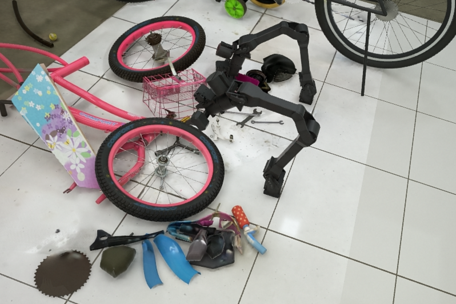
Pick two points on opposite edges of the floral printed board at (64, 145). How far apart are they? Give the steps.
Actual size: about 45.9 cm
Edge pixels: (26, 79), (88, 187)
Apparent size = sqrt((88 - 26)^2 + (187 - 79)^2) = 125 px
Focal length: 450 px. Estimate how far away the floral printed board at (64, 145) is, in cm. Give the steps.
Depth = focal length * actual size / apparent size = 450 * 45.9 / 125 = 165.2 cm
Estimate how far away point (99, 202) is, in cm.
157.6
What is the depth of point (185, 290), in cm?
144.2
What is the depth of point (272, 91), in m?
2.206
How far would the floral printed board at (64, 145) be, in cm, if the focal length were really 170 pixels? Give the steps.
Depth = focal length * actual size / apparent size = 170 * 45.9 / 125 = 62.4 cm
